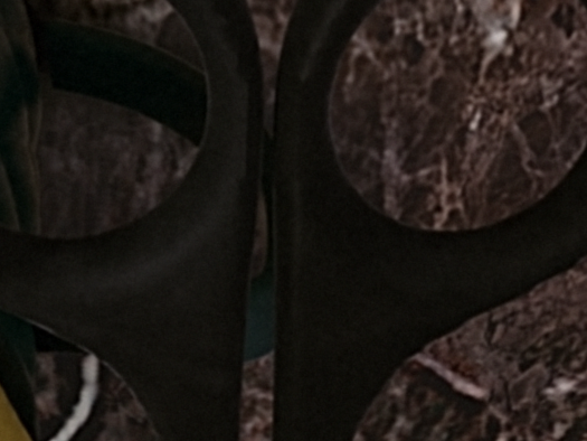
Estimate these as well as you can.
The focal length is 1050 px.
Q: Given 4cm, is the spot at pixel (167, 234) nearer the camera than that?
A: no
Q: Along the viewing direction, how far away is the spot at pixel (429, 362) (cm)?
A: about 26.2cm
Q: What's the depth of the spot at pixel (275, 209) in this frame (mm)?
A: about 74mm
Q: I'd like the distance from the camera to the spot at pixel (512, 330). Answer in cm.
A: about 25.6cm
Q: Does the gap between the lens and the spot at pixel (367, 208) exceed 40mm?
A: yes
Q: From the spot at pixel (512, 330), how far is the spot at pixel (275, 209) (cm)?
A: about 19.2cm
